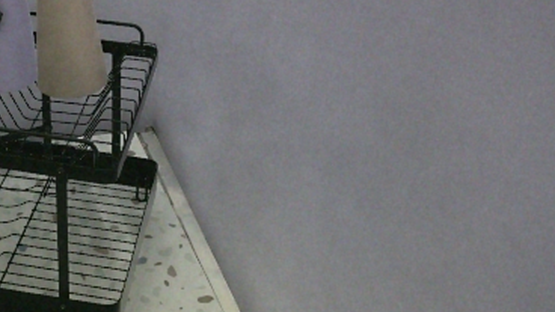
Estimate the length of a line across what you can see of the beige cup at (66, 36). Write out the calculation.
Actual size ~ 7.4 cm
Opposite edges: (36, 38), (99, 35)
Size in the image = sqrt((99 - 36)**2 + (38 - 35)**2) = 63 px
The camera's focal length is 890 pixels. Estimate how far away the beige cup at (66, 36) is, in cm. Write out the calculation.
Depth = focal length * actual size / size in the image = 890 * 7.4 / 63 = 104.5 cm
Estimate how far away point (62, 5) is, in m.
1.015
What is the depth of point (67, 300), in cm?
98.0
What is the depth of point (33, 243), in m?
1.162
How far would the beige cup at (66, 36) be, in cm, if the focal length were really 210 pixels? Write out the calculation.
Depth = focal length * actual size / size in the image = 210 * 7.4 / 63 = 24.7 cm
